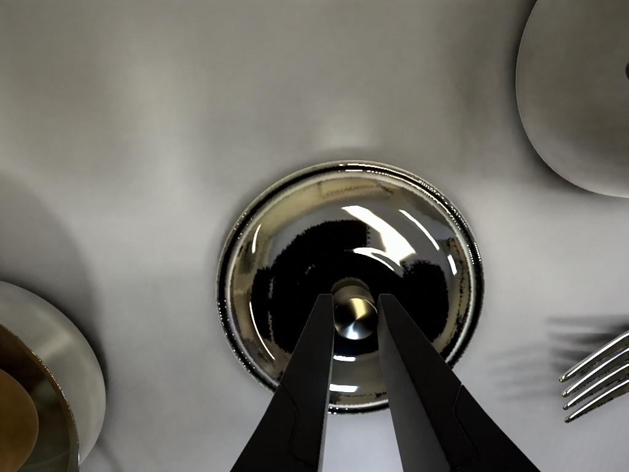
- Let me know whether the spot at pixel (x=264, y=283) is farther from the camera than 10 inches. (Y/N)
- N
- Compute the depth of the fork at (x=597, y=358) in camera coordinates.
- 4.9 inches
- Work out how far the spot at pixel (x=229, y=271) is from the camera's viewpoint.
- 4.8 inches
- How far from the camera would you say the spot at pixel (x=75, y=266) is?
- 5.0 inches
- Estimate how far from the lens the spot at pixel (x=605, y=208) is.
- 4.8 inches
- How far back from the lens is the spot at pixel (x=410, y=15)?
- 4.3 inches
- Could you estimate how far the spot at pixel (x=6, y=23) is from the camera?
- 4.4 inches
